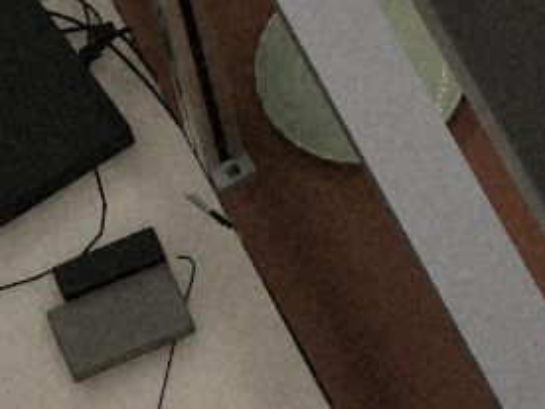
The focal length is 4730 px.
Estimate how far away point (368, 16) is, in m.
3.106
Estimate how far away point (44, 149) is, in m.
4.361
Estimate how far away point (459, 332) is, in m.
3.011
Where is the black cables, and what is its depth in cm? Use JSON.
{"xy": [101, 36], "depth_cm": 440.3}
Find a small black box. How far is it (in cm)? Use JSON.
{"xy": [70, 277], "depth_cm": 430.4}
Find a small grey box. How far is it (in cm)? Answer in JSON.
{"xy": [156, 321], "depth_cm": 429.2}
